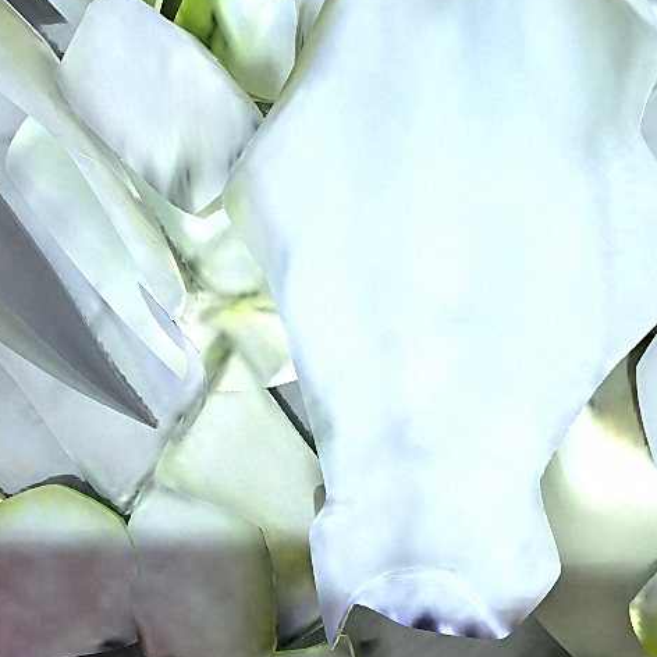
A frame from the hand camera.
Looking at this photo, what's the depth of the round vegetable peel located at (29,585)? Give it in mm.
185 millimetres
Looking at this photo, what's the depth of the spot at pixel (421,75)? Give it in mm.
119 millimetres
Looking at this photo, what's the depth of the spot at pixel (99,331)? Give it in mm.
171 millimetres
Looking at this photo, what's the depth of the spot at pixel (430,254)? Give it in mm.
133 millimetres
Looking at this photo, what's the depth of the spot at pixel (188,93)? Give it in mm.
136 millimetres
Looking at this photo, what's the depth of the spot at pixel (582,265)? Give it in mm.
127 millimetres
